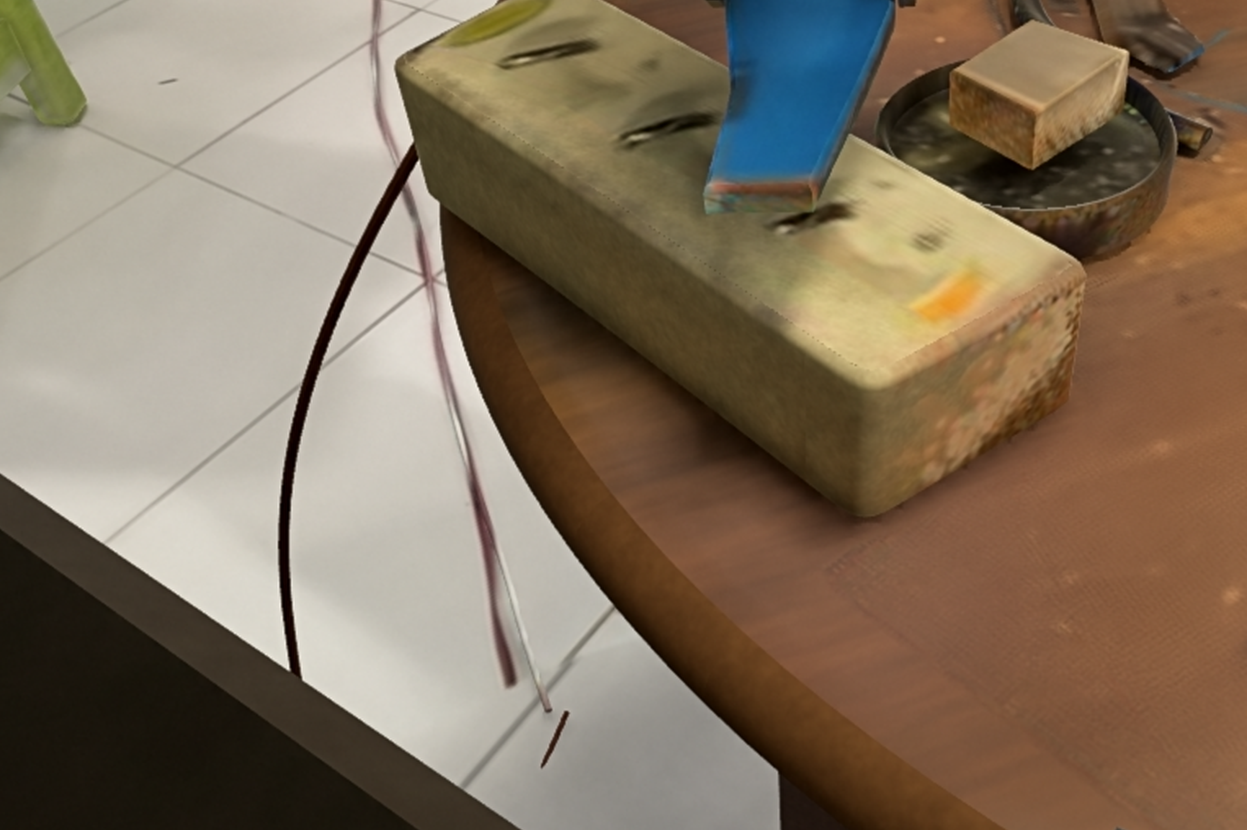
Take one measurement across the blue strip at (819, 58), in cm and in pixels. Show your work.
Actual size ~ 2.8 cm
Edges: (727, 48), (880, 65)
Apparent size = sqrt((880 - 727)**2 + (65 - 48)**2) = 154 px
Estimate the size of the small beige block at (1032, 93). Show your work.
Actual size ~ 3.6 cm
Edges: (968, 135), (1108, 45)
Apparent size = sqrt((1108 - 968)**2 + (135 - 45)**2) = 166 px
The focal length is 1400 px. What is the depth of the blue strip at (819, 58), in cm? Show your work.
Depth = focal length * actual size / apparent size = 1400 * 2.8 / 154 = 25.5 cm
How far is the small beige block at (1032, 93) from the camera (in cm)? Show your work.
Depth = focal length * actual size / apparent size = 1400 * 3.6 / 166 = 30.4 cm
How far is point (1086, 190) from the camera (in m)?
0.31
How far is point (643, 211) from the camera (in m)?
0.27
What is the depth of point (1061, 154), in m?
0.32
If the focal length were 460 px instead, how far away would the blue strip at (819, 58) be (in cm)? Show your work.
Depth = focal length * actual size / apparent size = 460 * 2.8 / 154 = 8.4 cm
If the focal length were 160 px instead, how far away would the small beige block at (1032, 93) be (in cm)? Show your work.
Depth = focal length * actual size / apparent size = 160 * 3.6 / 166 = 3.5 cm
